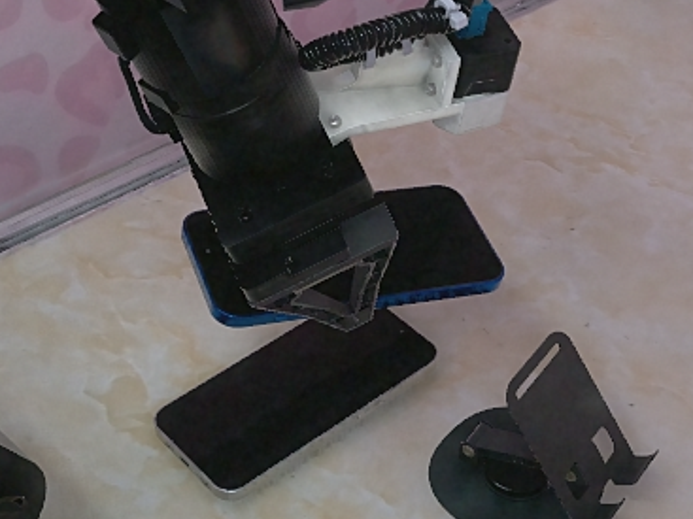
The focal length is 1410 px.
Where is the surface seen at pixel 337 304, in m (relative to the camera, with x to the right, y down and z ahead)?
(-0.004, 0.020, 0.635)

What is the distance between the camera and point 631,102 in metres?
0.94

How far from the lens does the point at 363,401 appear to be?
2.415 ft

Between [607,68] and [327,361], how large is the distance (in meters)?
0.34

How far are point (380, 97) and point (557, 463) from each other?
195mm

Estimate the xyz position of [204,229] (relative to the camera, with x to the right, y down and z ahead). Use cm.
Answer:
(-6.7, -1.4, 66.4)

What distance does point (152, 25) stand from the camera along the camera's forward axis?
1.653 ft

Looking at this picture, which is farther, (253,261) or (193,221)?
(193,221)

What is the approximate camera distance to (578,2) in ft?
3.40

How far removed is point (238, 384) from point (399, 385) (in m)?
0.09

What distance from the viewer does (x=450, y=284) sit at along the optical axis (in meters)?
0.67

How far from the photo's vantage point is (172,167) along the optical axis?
36.59 inches

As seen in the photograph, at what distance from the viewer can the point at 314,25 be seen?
1028mm

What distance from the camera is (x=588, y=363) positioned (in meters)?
0.77

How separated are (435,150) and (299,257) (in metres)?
0.34

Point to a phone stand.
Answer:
[520,468]
